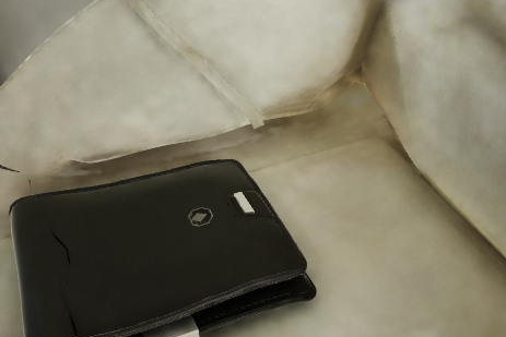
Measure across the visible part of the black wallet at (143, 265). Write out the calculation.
True size ~ 10.8 cm
Endpoints: (19, 290), (291, 237)
Apparent size = sqrt((291 - 19)**2 + (290 - 237)**2) = 277 px
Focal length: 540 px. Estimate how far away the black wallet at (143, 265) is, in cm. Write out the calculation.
Distance = focal length * true size / apparent size = 540 * 10.8 / 277 = 21.1 cm
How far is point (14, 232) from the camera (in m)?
0.225
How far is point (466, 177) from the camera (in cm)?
26.8
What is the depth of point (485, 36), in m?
0.269
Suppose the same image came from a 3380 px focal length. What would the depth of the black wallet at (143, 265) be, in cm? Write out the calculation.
Distance = focal length * true size / apparent size = 3380 * 10.8 / 277 = 131.8 cm
